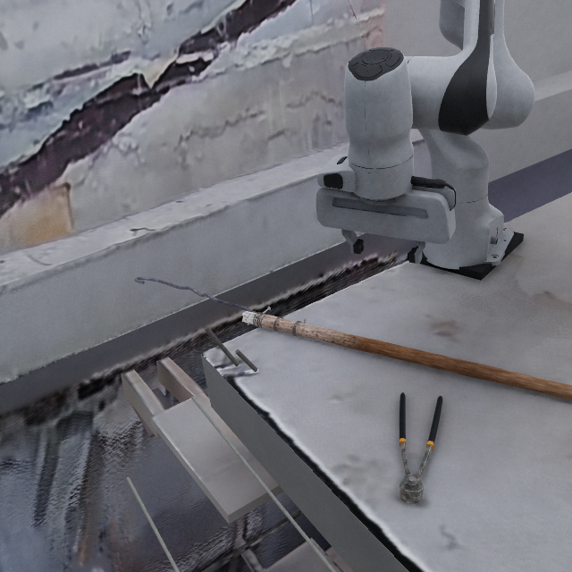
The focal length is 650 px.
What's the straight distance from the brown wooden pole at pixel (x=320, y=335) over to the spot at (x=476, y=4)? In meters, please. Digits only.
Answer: 0.59
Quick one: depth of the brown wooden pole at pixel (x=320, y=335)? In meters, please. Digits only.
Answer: 1.17
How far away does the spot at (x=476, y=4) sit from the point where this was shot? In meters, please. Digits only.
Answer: 0.86
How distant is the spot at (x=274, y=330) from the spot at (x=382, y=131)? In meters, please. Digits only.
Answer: 0.51
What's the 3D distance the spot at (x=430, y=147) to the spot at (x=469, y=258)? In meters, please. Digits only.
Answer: 0.24
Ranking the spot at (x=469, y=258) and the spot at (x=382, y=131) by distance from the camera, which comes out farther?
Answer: spot at (x=469, y=258)
